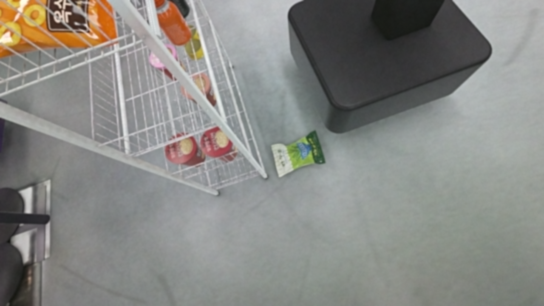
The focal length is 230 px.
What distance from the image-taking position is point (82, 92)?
1437 millimetres

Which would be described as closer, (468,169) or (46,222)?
(468,169)

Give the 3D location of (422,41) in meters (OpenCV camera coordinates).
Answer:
(0.564, -0.420, 0.875)

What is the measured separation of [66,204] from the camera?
120.5 cm

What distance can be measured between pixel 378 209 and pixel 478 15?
3.901 ft

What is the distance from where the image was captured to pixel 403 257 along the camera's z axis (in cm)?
92.8

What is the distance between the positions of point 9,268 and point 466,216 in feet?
6.767

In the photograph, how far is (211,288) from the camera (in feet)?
3.233

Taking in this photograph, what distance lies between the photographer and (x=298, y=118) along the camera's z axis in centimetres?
118.5

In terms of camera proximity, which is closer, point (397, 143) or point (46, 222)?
point (397, 143)

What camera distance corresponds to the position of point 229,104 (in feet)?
4.153

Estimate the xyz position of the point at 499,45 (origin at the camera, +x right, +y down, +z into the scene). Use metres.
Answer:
(1.137, -0.538, 1.166)

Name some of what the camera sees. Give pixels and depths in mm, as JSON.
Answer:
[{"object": "white wire rack", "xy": [14, 116], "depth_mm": 340}]

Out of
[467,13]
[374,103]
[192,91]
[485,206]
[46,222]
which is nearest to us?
[192,91]

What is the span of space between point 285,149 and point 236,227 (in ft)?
1.364

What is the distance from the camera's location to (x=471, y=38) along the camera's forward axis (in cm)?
85.2

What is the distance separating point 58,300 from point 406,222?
1.573 meters

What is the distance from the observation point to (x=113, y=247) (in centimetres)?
109.9
